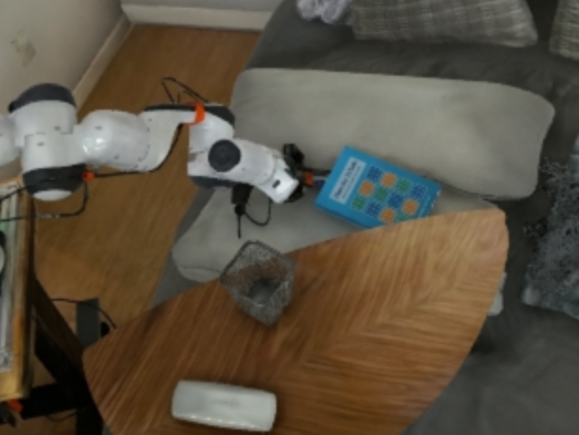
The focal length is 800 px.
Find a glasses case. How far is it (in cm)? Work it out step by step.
Pixel: (197, 409)
Opposite edges: (172, 398), (276, 413)
Size in the image = √((276 - 172)² + (413 - 398)²) = 105 px
True size ≈ 16.6 cm
Depth = focal length × true size / size in the image = 800 × 16.6 / 105 = 126.5 cm
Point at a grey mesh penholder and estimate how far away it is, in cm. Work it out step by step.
Pixel: (258, 297)
Opposite edges: (233, 259), (290, 302)
Size in the image = √((290 - 233)² + (302 - 259)²) = 71 px
True size ≈ 12.3 cm
Depth = focal length × true size / size in the image = 800 × 12.3 / 71 = 138.6 cm
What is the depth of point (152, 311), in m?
1.40
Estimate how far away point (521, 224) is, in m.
1.92
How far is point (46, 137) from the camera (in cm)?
142.1
